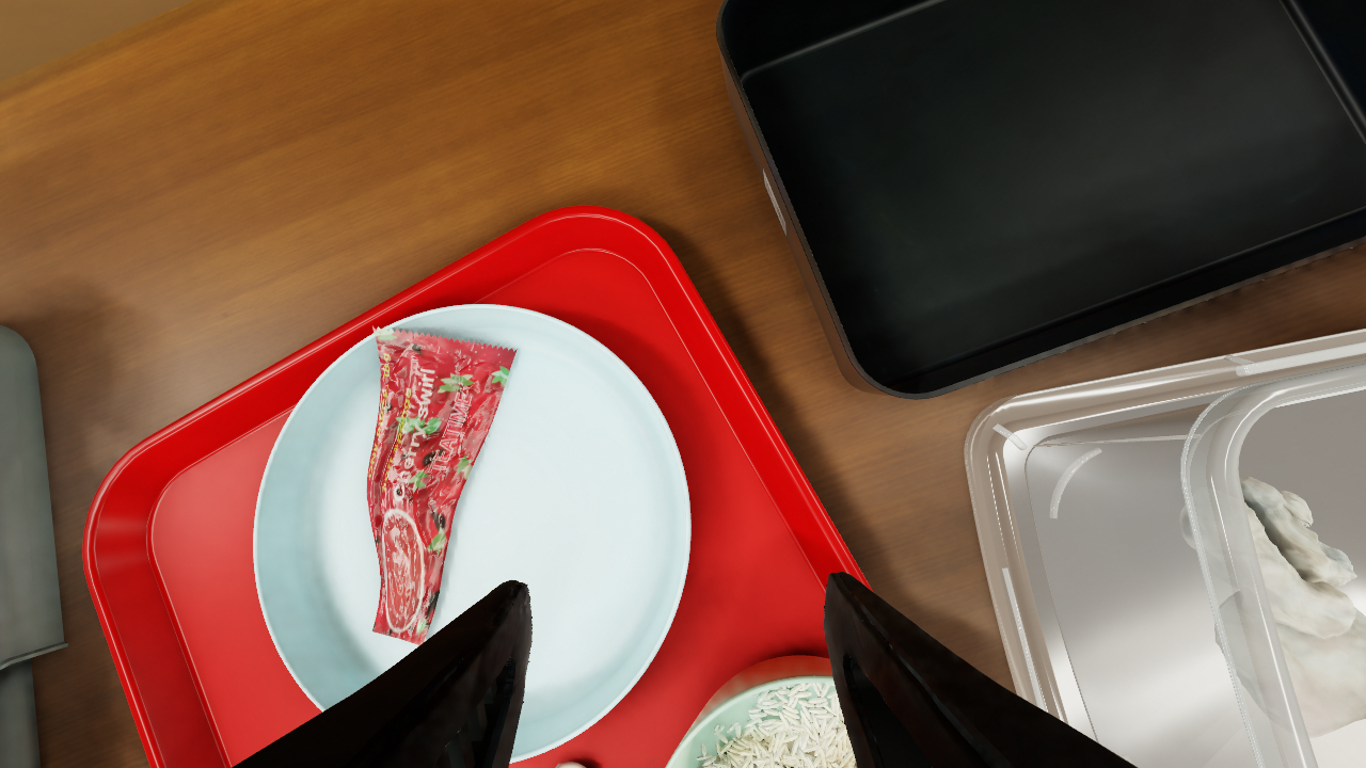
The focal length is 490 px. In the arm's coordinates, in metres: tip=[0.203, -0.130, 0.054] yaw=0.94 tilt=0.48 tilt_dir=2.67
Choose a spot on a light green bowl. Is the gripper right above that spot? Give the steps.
Light green bowl: pixel (785, 669)
Spot straight below the gripper: (702, 510)
Error right in the picture ≈ 0.030 m
Error up in the picture ≈ -0.051 m
Picture right, in the arm's axes = (cos(yaw), sin(yaw)) = (cos(0.94), sin(0.94)) = (0.590, 0.808)
Picture up, in the arm's axes = (-sin(yaw), cos(yaw)) = (-0.808, 0.590)
Move = error right × picture right + error up × picture up = 0.030 × (0.590, 0.808) + (-0.051) × (-0.808, 0.590) = (0.059, -0.006) m
New position = tip + move = (0.203, -0.130) + (0.059, -0.006) = (0.262, -0.136) m
Distance to move = √(0.059² + (-0.006)²) = 0.059 m
Lined up (within 0.02 m)? 0.059 ≥ 0.02, so no
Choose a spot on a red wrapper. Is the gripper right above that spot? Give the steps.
Red wrapper: pixel (432, 400)
Spot straight below the gripper: (702, 510)
Error right in the picture ≈ -0.117 m
Error up in the picture ≈ 0.050 m
Picture right, in the arm's axes = (cos(yaw), sin(yaw)) = (cos(0.94), sin(0.94)) = (0.590, 0.808)
Picture up, in the arm's axes = (-sin(yaw), cos(yaw)) = (-0.808, 0.590)
Move = error right × picture right + error up × picture up = -0.117 × (0.590, 0.808) + 0.050 × (-0.808, 0.590) = (-0.109, -0.065) m
New position = tip + move = (0.203, -0.130) + (-0.109, -0.065) = (0.094, -0.195) m
Distance to move = √((-0.109)² + (-0.065)²) = 0.127 m
Lined up (within 0.02 m)? 0.127 ≥ 0.02, so no
